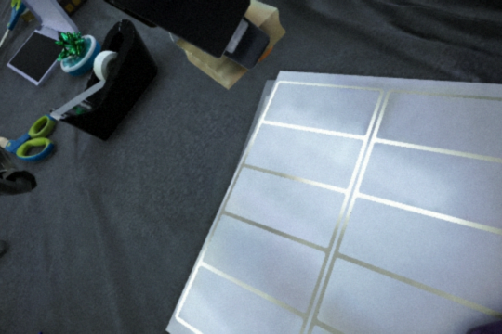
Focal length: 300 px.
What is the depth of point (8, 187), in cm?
8.8
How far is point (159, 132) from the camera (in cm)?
37.8
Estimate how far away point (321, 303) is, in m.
0.22
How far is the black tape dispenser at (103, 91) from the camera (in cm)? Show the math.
Actual size ~ 14.3 cm
Edges: (76, 128), (143, 39)
Apparent size = sqrt((143 - 76)**2 + (128 - 39)**2) = 111 px
Depth = focal length * actual size / apparent size = 300 * 14.3 / 111 = 38.6 cm
